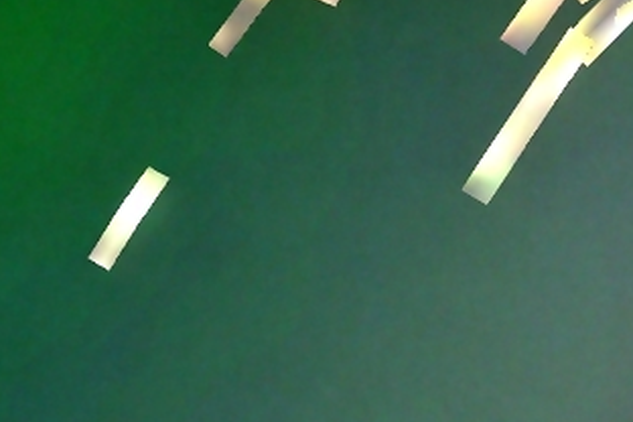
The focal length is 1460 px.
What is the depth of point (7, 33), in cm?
16.9
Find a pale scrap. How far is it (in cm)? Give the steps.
Pixel: (104, 258)
Edges: (98, 263), (158, 172)
Apparent span = √((158 - 98)² + (263 - 172)²) = 109 px
Physical span ≈ 1.2 cm
Distance = focal length × physical span / apparent span = 1460 × 1.2 / 109 = 16.1 cm
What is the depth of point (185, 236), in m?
0.157
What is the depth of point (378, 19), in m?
0.164
